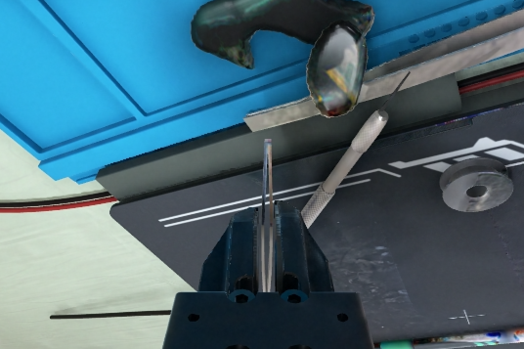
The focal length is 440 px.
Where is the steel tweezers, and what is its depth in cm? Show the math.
Position in the image: (486, 48)
Edge pixels: (460, 32), (473, 66)
Size in pixels = sqrt((473 - 460)^2 + (66 - 32)^2) = 36 px
Actual size ≈ 1.5 cm
Depth = focal length * actual size / size in pixels = 440 * 1.5 / 36 = 18.3 cm
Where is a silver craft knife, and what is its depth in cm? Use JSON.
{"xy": [330, 187], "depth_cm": 21.2}
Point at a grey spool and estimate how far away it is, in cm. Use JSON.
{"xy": [461, 180], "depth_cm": 19.8}
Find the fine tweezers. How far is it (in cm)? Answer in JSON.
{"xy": [269, 150], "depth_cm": 13.7}
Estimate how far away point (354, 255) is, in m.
0.27
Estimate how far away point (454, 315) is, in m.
0.31
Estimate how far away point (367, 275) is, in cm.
28.1
